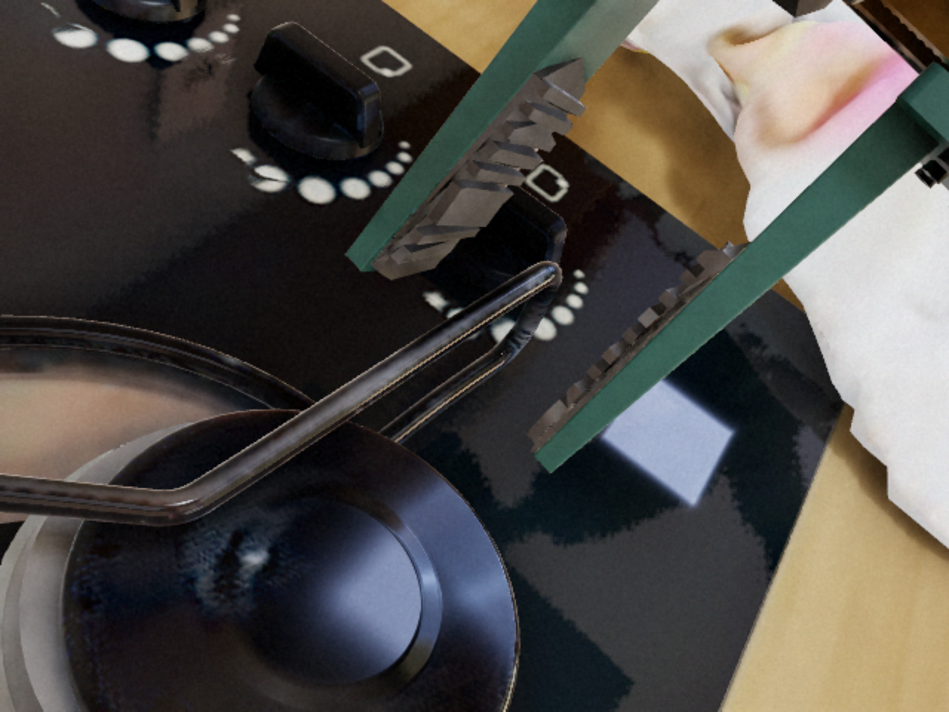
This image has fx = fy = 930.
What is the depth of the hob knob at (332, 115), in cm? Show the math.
Physical span ≈ 3.6 cm
Opposite edges: (258, 59), (376, 148)
Apparent span = sqrt((376 - 258)^2 + (148 - 59)^2) = 148 px
Distance = focal length * physical span / apparent span = 930 * 3.6 / 148 = 22.6 cm
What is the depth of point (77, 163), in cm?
20.0
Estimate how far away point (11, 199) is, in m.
0.188
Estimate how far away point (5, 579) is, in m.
0.120
